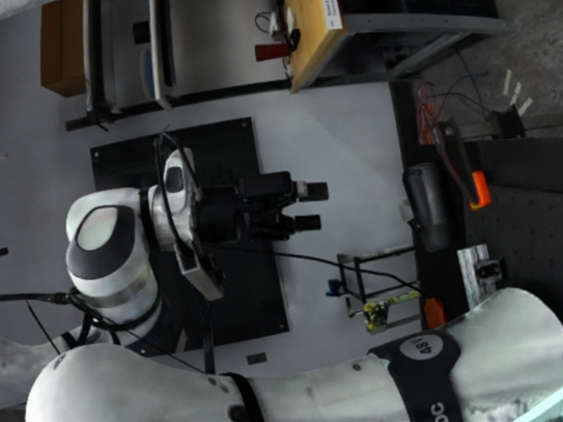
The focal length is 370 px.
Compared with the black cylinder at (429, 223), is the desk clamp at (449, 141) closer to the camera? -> yes
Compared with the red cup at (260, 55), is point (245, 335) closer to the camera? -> no
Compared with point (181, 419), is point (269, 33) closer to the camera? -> no
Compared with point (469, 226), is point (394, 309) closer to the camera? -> no
